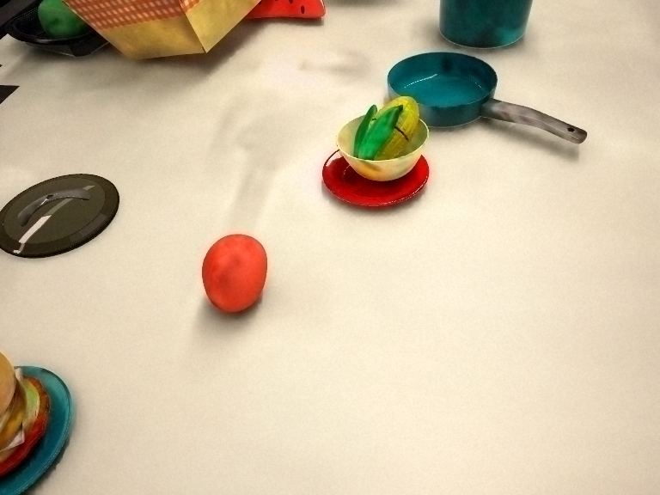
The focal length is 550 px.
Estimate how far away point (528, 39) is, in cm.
68.2
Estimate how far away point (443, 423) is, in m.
0.341
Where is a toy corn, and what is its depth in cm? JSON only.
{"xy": [377, 126], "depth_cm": 47.2}
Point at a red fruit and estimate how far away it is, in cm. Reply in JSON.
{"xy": [231, 271], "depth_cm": 37.7}
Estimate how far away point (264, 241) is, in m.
0.465
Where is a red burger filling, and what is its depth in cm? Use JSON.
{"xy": [38, 424], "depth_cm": 33.8}
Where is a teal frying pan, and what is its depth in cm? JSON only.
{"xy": [467, 83], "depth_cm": 61.5}
